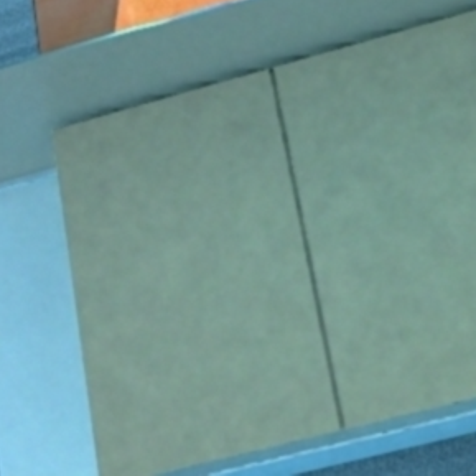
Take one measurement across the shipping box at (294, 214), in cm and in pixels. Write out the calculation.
Actual span ≈ 38.8 cm
Edge pixels: (256, 72), (354, 437)
Span in pixels = √((354 − 256)² + (437 − 72)²) = 378 px
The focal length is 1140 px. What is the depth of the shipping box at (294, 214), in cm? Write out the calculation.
Distance from the camera = focal length × actual span / span in pixels = 1140 × 38.8 / 378 = 117.0 cm
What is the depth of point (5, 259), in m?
1.350
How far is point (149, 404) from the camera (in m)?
1.130
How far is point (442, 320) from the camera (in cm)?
109.5
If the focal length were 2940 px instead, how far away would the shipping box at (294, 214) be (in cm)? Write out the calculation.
Distance from the camera = focal length × actual span / span in pixels = 2940 × 38.8 / 378 = 301.8 cm
